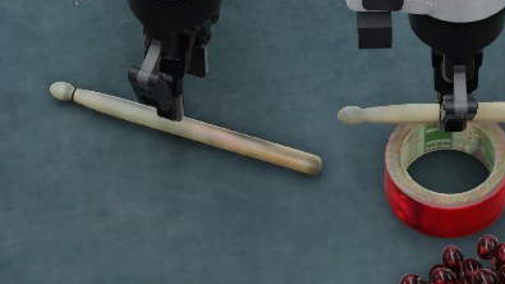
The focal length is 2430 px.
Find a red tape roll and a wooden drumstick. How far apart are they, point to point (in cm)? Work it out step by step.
Red tape roll: pixel (450, 218), depth ≈ 194.0 cm
Wooden drumstick: pixel (96, 100), depth ≈ 202.8 cm
Gap across the image ≈ 30.9 cm
Depth gap = 202.8 - 194.0 = 8.8 cm
Straight-line distance = √(gap across the image² + depth gap²) = √(30.9² + 8.8²) = 32.1 cm
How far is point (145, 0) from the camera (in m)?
1.832
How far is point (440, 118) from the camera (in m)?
1.931
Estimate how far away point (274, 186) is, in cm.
199.3
